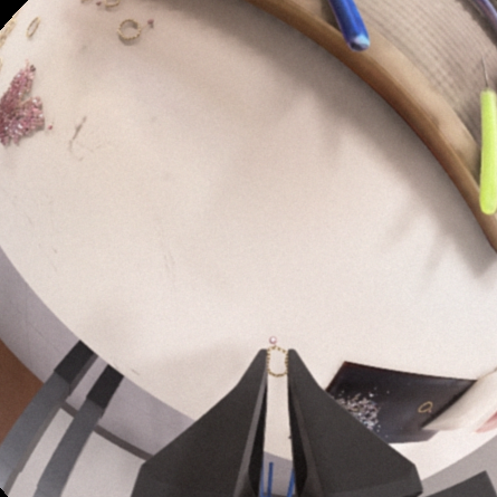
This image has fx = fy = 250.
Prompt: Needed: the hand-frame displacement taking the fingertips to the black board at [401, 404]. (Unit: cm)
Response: right 10 cm, down 9 cm, forward 2 cm

